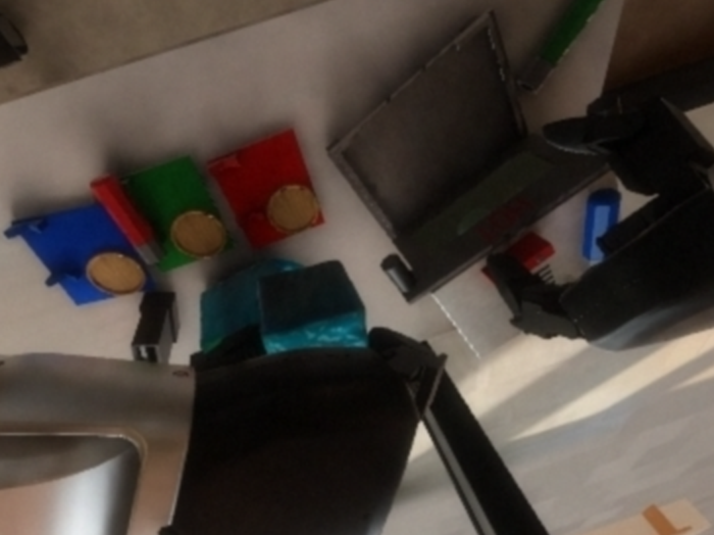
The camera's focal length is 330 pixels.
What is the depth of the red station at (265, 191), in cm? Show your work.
Real span ≈ 9.1 cm
Edge pixels: (248, 145), (284, 238)
Span in pixels = √((284 - 248)² + (238 - 145)²) = 100 px
Distance from the camera = focal length · real span / span in pixels = 330 · 9.1 / 100 = 30.0 cm
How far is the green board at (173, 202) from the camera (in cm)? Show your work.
Real span ≈ 9.0 cm
Edge pixels: (157, 164), (198, 260)
Span in pixels = √((198 - 157)² + (260 - 164)²) = 104 px
Distance from the camera = focal length · real span / span in pixels = 330 · 9.0 / 104 = 28.6 cm
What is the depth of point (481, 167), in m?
0.32
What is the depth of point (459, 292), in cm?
28.3
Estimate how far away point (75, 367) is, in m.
0.09
